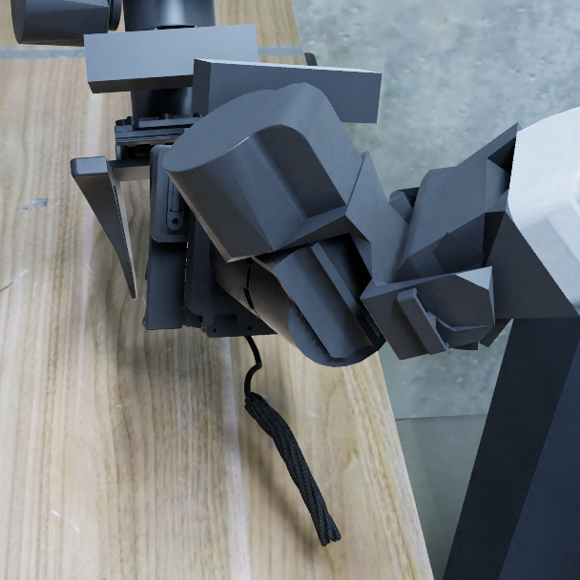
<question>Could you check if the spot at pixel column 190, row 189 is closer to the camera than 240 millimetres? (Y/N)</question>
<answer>N</answer>
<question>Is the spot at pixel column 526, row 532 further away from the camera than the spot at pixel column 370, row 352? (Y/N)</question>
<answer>Y</answer>
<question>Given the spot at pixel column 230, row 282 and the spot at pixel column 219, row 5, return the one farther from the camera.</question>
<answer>The spot at pixel column 219, row 5</answer>
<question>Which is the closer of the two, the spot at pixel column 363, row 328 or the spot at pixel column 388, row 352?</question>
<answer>The spot at pixel column 363, row 328</answer>
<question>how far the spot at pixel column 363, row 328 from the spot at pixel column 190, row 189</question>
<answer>97 millimetres</answer>
